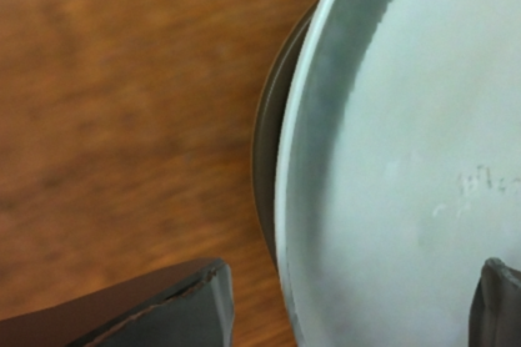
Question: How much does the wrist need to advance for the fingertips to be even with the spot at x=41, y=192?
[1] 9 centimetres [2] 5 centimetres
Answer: 2

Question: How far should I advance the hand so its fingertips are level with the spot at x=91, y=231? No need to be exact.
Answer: 5 centimetres

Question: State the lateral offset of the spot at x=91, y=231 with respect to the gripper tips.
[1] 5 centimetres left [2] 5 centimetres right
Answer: 1

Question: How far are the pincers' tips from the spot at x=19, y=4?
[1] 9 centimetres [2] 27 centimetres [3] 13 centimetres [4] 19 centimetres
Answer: 1

